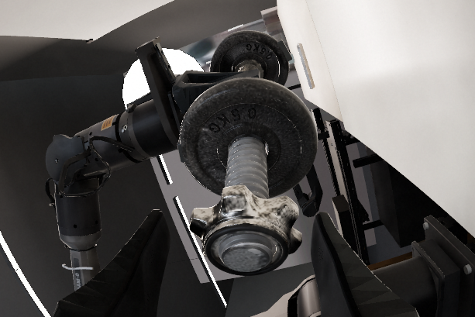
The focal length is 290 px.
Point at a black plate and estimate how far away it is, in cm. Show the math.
Location: (212, 129)
Endpoints: (179, 134), (317, 140)
Size in pixels = √((317 − 179)² + (140 − 134)²) = 138 px
Actual size ≈ 8.9 cm
Distance = focal length × actual size ÷ size in pixels = 290 × 8.9 ÷ 138 = 18.7 cm
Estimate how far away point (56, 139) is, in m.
0.279
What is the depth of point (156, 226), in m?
0.124
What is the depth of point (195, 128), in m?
0.180
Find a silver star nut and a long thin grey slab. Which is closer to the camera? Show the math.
Silver star nut: pixel (275, 223), depth ≈ 12.1 cm
Long thin grey slab: pixel (304, 67), depth ≈ 141.3 cm
Compare the depths: 12.1 < 141.3
Closer to the camera: silver star nut
